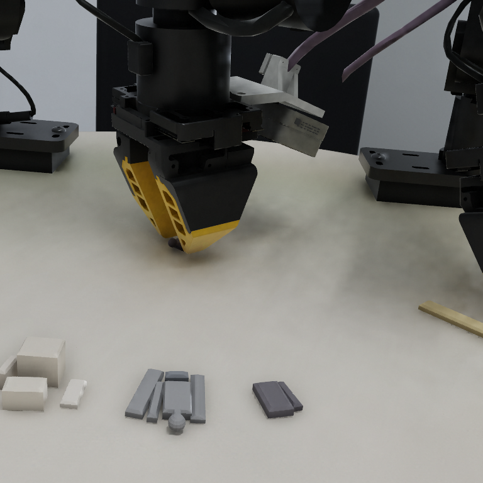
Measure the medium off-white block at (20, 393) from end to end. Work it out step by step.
True size ≈ 1.9 cm
Opposite edges: (1, 393), (47, 393)
Apparent size = 47 - 1 = 46 px
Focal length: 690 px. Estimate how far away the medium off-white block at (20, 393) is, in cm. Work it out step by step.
Distance = focal length × true size / apparent size = 690 × 1.9 / 46 = 28.5 cm
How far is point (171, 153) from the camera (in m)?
0.395
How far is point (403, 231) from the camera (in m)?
0.531
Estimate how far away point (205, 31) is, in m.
0.388
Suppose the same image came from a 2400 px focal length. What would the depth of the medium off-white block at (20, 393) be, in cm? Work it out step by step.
Distance = focal length × true size / apparent size = 2400 × 1.9 / 46 = 99.1 cm
